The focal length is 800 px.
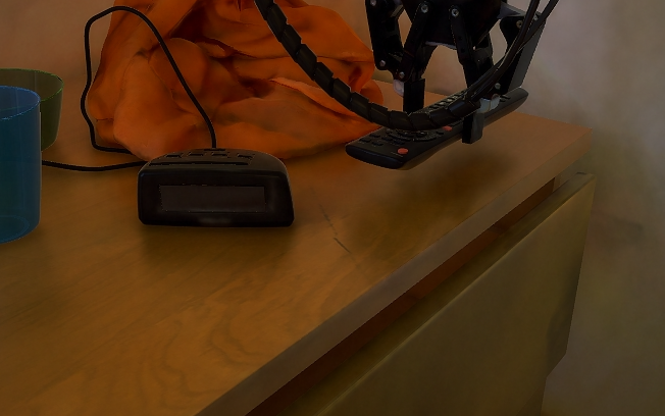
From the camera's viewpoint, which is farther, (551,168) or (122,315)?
(551,168)

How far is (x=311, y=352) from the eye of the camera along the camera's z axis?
1.410ft

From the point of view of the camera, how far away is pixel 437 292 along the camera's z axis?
1.810 ft

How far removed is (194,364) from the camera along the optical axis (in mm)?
394

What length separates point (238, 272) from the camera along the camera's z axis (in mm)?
476

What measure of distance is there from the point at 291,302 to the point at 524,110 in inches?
18.80

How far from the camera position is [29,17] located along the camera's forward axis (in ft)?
2.640

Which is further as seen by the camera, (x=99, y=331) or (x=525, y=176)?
(x=525, y=176)

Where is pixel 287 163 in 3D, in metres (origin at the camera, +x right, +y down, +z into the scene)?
(-0.036, -0.035, 0.634)

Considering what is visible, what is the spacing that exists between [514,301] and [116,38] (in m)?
0.401

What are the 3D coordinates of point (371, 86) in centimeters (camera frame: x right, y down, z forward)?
(3.9, -12.2, 80.2)

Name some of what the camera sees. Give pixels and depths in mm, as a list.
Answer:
- black power cord (124, 150): 640 mm

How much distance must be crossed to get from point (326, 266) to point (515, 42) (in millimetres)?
171

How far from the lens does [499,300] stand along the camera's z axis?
61.9 centimetres

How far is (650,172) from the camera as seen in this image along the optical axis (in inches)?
30.80

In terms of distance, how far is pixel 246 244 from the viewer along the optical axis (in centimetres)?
50.9

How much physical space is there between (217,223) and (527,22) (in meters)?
0.233

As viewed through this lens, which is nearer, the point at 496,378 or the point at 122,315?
the point at 122,315
